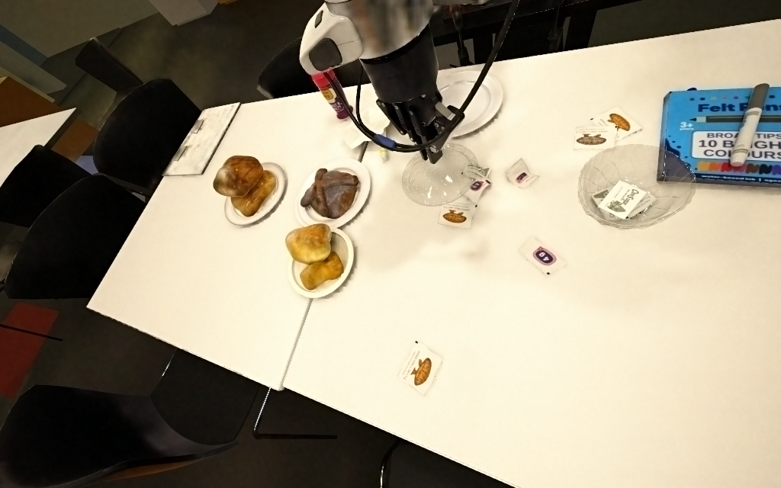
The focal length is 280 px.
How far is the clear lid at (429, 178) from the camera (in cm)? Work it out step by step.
True span ~ 12.3 cm
Endpoints: (402, 188), (478, 163)
Span in the image = sqrt((478 - 402)**2 + (188 - 163)**2) = 80 px
Depth = focal length * true span / span in the image = 280 * 12.3 / 80 = 43.0 cm
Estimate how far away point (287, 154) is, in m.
0.749
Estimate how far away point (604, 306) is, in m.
0.372
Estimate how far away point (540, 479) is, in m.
0.326
